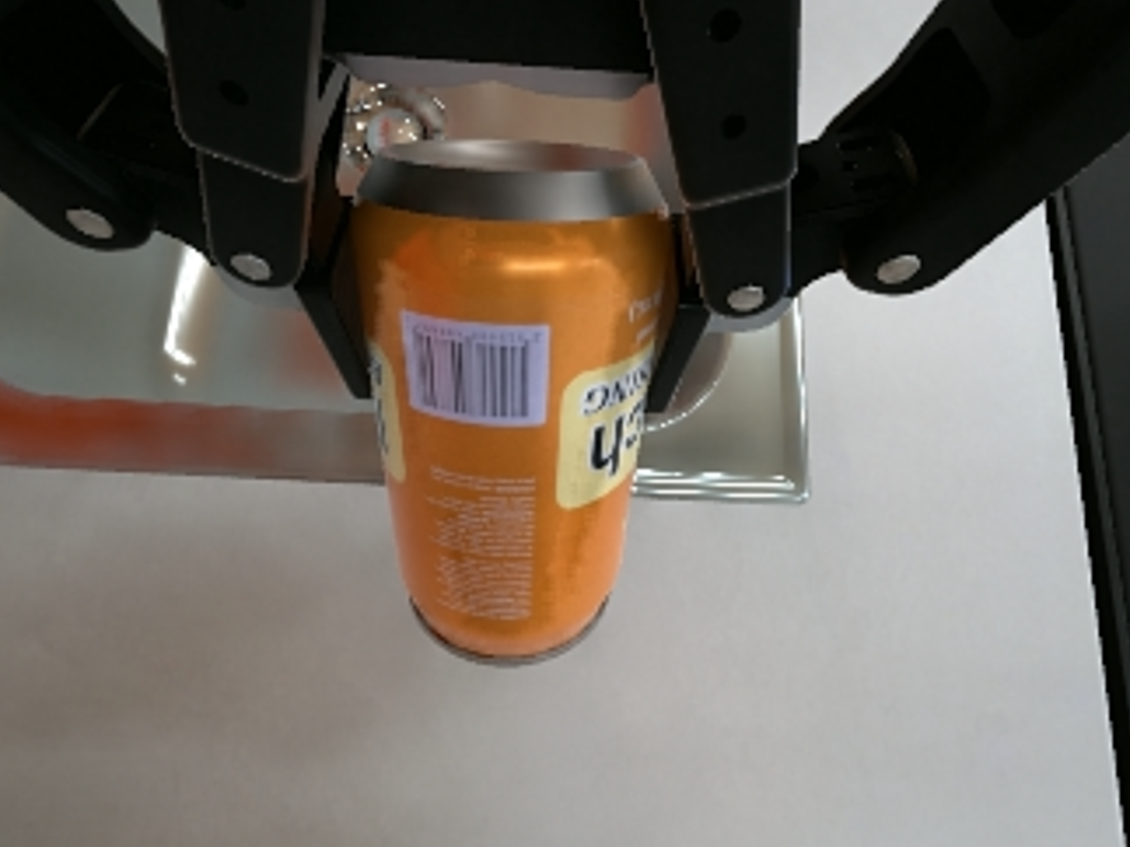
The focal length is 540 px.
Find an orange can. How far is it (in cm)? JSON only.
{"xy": [484, 460], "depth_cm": 9.0}
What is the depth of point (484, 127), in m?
0.362
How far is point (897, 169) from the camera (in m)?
0.071
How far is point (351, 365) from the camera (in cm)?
10.2
